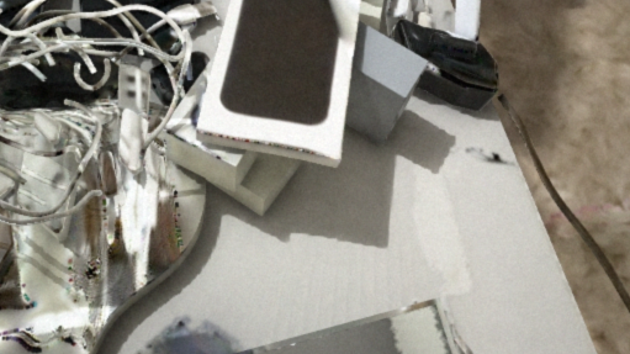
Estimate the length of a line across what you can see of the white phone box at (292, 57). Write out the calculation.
Physical size ≈ 8.9 cm
Opposite edges: (218, 43), (351, 69)
Apparent size = sqrt((351 - 218)^2 + (69 - 43)^2) = 136 px
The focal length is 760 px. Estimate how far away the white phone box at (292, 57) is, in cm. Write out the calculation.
Depth = focal length * physical size / apparent size = 760 * 8.9 / 136 = 49.7 cm
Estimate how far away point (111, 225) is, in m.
0.496
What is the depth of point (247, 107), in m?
0.483
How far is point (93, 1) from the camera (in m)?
0.592
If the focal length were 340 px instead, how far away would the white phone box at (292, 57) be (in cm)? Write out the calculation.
Depth = focal length * physical size / apparent size = 340 * 8.9 / 136 = 22.2 cm
